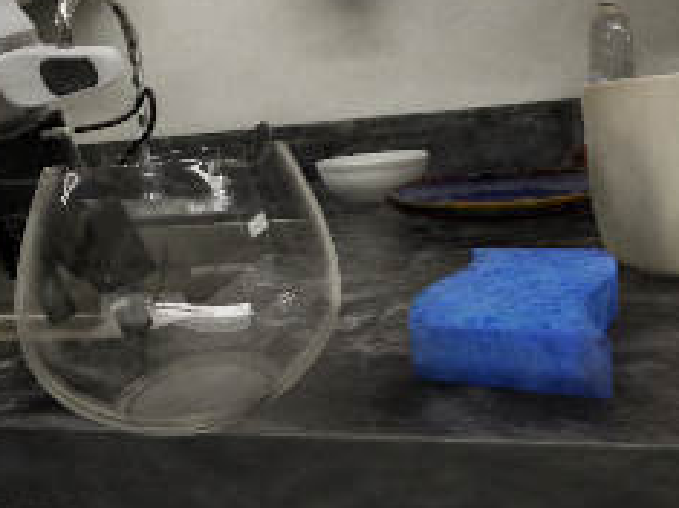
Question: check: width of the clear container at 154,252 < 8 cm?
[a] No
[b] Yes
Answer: a

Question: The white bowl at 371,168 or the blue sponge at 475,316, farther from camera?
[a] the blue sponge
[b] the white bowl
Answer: b

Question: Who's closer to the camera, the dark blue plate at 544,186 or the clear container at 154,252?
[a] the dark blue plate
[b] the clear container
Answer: b

